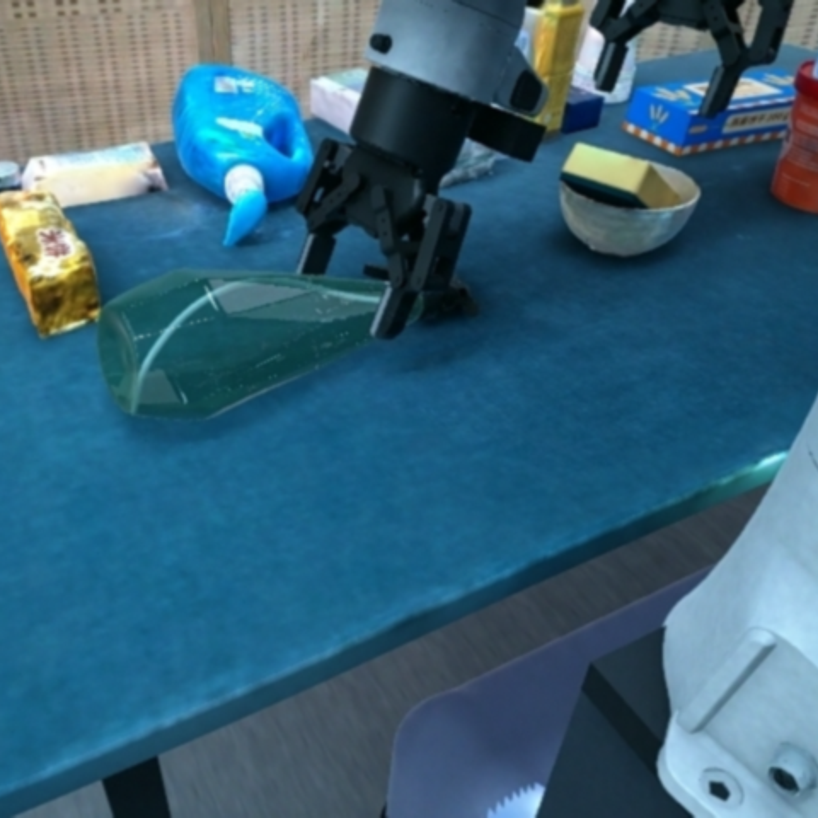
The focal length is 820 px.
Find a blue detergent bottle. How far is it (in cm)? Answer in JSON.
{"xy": [256, 113], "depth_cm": 83.3}
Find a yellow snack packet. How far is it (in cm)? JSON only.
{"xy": [53, 287], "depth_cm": 62.5}
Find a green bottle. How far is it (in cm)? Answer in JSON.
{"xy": [232, 338], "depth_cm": 49.9}
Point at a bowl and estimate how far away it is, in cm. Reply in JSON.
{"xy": [609, 229], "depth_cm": 69.5}
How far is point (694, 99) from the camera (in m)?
0.924
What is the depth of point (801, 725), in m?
0.302
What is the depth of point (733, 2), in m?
0.611
